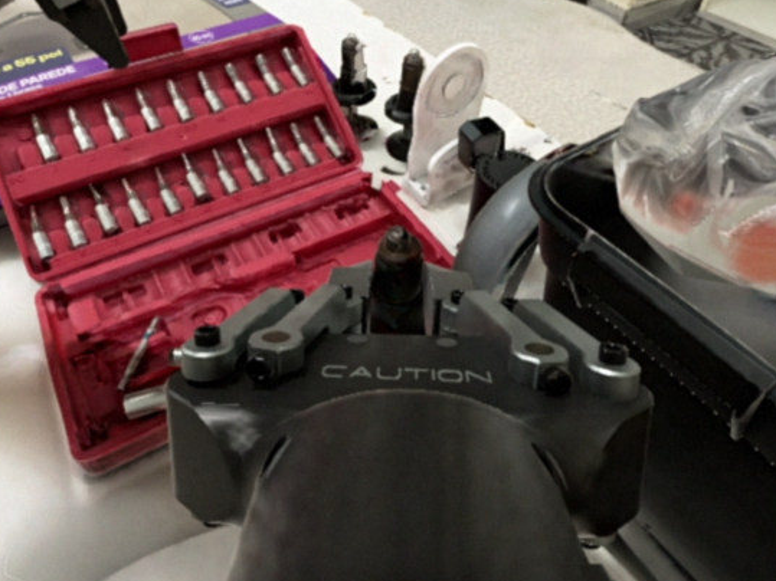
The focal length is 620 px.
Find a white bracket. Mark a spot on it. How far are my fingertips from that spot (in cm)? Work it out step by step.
Where the fingertips would meet: pixel (397, 268), depth ~ 23.5 cm
White bracket: pixel (439, 167), depth ~ 44.2 cm
Ahead = object depth - fingertip depth = 44.2 - 23.5 = 20.7 cm
Right of the fingertips ~ 4.3 cm
Down from the fingertips ~ -6.0 cm
Distance = sqrt(ahead**2 + right**2 + down**2) = sqrt(20.7**2 + 4.3**2 + (-6.0)**2) = 22.0 cm
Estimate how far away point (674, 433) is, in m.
0.24
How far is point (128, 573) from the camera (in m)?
0.26
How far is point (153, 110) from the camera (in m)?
0.44
